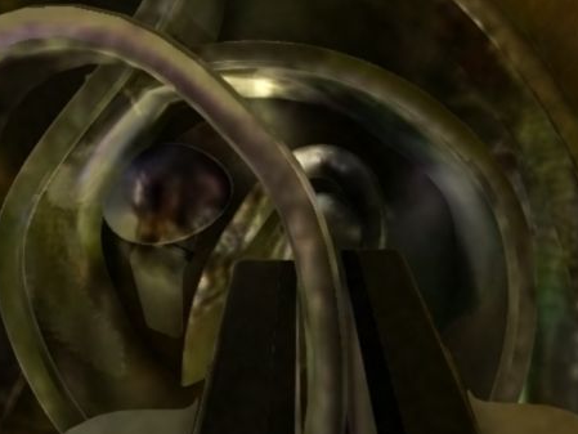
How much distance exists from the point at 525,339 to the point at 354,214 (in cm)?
4.8

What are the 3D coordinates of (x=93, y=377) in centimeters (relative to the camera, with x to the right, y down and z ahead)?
(-4.3, 3.6, 12.8)

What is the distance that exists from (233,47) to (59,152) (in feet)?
0.129

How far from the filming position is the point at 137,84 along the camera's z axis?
116 mm

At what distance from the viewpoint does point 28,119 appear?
149mm

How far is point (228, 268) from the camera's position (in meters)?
0.145

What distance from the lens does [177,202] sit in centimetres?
14.2

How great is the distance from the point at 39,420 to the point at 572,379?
0.141m

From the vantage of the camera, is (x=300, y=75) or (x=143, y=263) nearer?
(x=300, y=75)

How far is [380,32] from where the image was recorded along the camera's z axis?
0.138 metres

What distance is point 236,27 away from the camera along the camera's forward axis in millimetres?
144

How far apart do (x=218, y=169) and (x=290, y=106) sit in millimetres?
25

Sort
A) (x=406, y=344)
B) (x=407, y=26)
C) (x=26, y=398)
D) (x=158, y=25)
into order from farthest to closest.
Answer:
(x=26, y=398) → (x=407, y=26) → (x=158, y=25) → (x=406, y=344)

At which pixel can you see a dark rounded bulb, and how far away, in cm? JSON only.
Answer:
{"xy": [198, 193], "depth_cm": 14.2}

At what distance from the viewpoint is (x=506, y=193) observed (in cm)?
11.0

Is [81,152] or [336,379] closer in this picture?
[336,379]

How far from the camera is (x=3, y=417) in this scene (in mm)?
149

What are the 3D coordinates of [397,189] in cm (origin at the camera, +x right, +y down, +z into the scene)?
(2.8, -0.7, 14.7)
